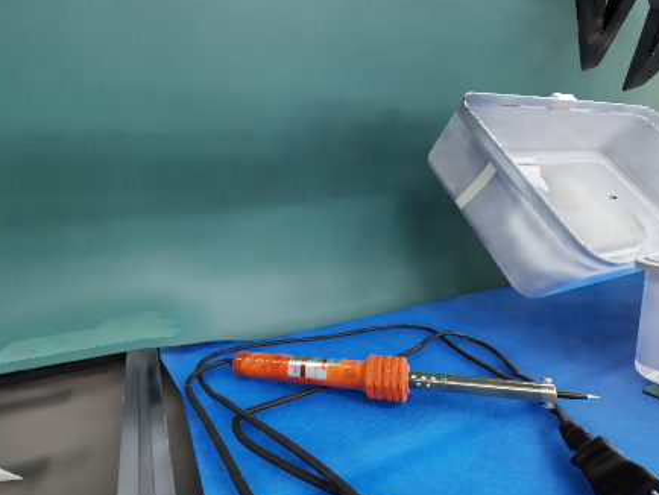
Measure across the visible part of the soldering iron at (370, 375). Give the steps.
Real size: about 19.5 cm
Opposite edges: (232, 360), (580, 399)
Size in pixels = sqrt((580 - 232)^2 + (399 - 360)^2) = 350 px
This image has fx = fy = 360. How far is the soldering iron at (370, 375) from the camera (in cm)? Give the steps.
Distance = focal length * real size / size in pixels = 360 * 19.5 / 350 = 20.1 cm
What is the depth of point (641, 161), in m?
0.439
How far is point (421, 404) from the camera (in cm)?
21.2
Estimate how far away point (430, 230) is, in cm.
41.7
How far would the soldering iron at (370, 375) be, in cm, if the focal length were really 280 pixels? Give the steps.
Distance = focal length * real size / size in pixels = 280 * 19.5 / 350 = 15.6 cm
